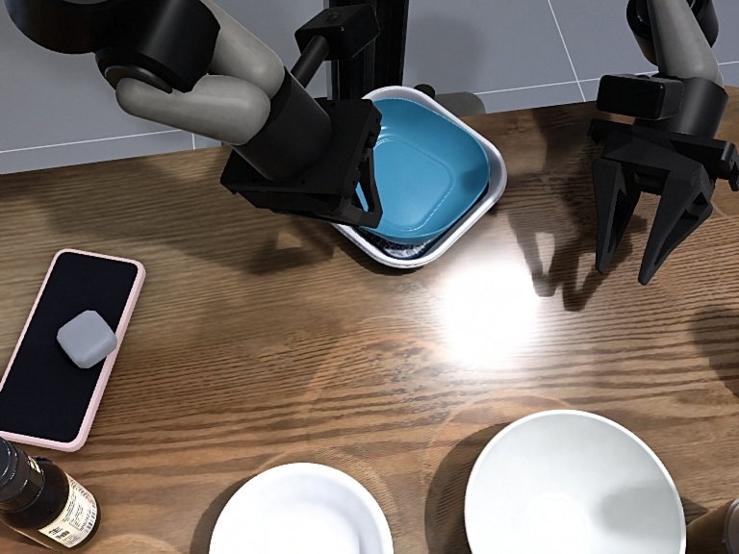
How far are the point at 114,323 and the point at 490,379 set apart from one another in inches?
11.69

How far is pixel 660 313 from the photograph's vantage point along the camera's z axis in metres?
0.673

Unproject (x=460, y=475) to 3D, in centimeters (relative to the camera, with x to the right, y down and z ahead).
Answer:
(6.7, 14.6, 61.0)

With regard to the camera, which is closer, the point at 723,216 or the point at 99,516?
the point at 99,516

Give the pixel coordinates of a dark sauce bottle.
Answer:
(62, 508)

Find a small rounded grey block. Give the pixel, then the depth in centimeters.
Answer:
[90, 336], 61.9 centimeters

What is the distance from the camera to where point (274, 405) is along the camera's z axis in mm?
632

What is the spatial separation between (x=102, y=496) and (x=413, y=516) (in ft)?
0.737

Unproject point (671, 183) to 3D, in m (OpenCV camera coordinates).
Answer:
(0.204, -0.063, 0.560)

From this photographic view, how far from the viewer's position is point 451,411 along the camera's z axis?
2.074 ft

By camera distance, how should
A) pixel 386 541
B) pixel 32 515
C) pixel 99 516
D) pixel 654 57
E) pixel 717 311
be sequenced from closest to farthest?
pixel 32 515 < pixel 386 541 < pixel 99 516 < pixel 654 57 < pixel 717 311

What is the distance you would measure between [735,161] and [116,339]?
46.5 centimetres

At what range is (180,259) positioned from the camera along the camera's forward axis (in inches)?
27.09

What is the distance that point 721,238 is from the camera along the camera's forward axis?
70.7cm

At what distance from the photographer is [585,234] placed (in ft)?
2.317

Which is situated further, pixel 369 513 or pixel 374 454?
pixel 374 454

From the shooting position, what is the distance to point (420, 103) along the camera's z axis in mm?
733

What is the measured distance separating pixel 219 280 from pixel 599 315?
0.311 metres

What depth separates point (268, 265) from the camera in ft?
2.253
